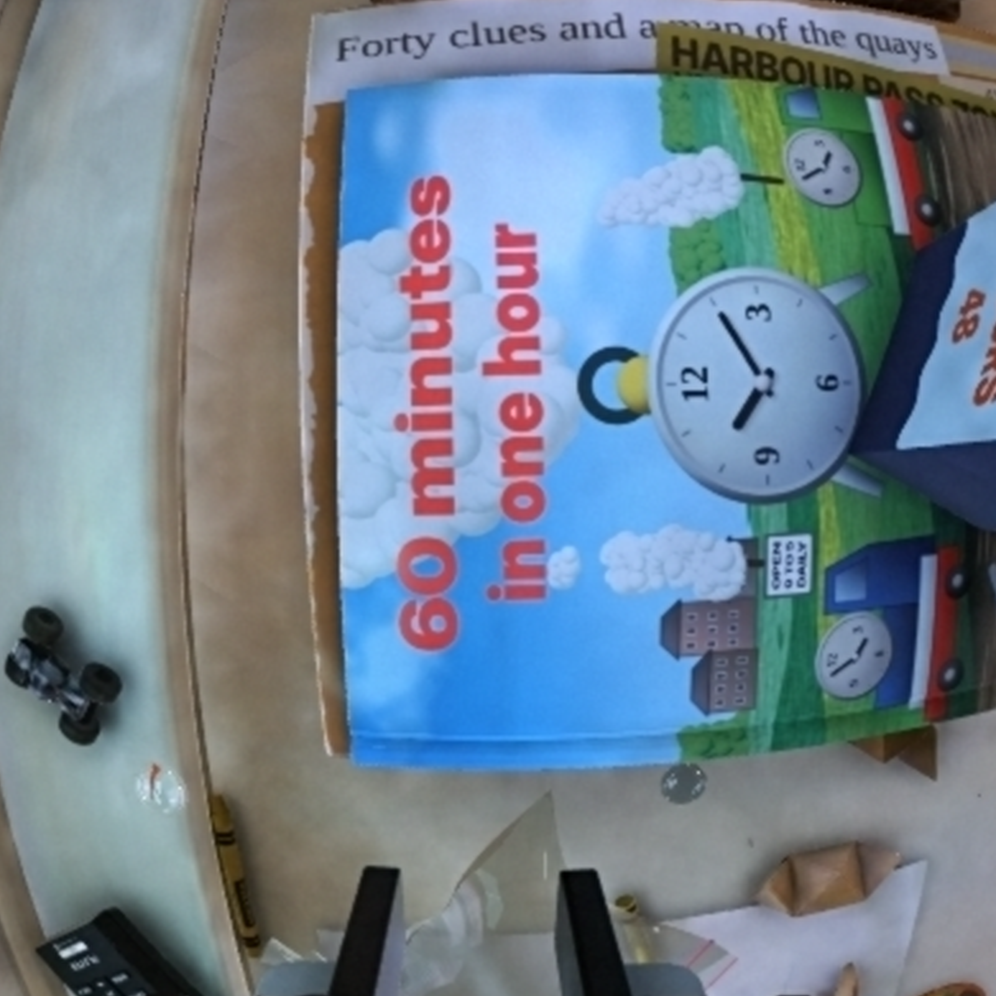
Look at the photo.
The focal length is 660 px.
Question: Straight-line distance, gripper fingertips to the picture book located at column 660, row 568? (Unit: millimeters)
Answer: 96 mm

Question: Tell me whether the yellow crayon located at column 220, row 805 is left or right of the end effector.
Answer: Left

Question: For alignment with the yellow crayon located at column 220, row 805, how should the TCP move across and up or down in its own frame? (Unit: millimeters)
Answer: Left by 109 mm, down by 61 mm

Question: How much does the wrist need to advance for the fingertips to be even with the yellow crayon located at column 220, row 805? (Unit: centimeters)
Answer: 13 cm

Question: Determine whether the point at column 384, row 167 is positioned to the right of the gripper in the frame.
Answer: No

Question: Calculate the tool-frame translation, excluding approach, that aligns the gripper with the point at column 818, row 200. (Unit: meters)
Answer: Right by 0.10 m, up by 0.16 m

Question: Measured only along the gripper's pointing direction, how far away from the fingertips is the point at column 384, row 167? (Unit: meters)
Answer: 0.07 m

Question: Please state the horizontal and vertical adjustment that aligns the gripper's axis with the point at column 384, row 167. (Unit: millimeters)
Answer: Left by 28 mm, up by 171 mm

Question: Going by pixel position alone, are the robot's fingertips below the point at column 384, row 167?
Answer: Yes

